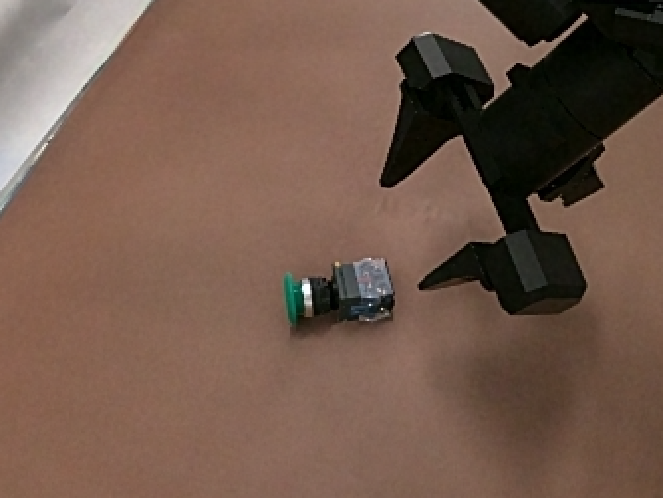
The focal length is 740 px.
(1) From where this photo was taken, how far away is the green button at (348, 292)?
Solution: approx. 532 mm
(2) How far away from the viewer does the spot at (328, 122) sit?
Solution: approx. 708 mm
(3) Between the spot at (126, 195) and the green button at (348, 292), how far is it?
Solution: approx. 252 mm
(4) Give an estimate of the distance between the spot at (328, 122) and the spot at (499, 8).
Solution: approx. 355 mm
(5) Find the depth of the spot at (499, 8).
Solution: approx. 366 mm
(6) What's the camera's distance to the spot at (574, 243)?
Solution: approx. 589 mm
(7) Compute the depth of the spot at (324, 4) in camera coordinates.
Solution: approx. 854 mm
